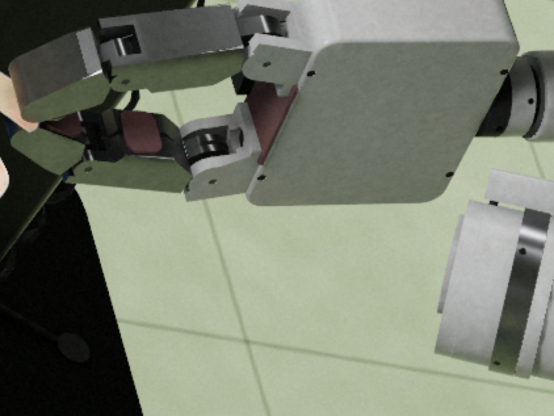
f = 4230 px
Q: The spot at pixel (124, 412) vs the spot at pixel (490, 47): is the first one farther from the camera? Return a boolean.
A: true
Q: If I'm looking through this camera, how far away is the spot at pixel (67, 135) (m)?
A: 2.36
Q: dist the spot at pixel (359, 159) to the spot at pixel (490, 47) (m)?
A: 0.11
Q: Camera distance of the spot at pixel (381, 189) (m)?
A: 2.48
